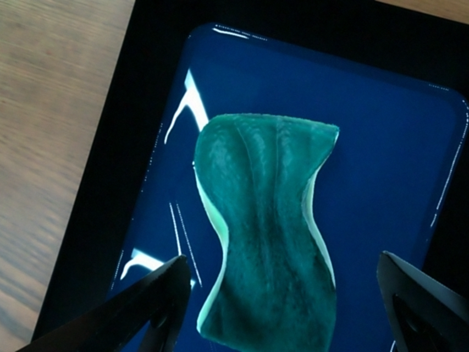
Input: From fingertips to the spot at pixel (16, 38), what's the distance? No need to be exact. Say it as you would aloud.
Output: twenty-three centimetres
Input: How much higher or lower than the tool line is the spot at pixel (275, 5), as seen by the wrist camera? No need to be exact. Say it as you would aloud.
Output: up: eleven centimetres
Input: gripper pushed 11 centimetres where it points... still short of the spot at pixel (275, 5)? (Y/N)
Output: N
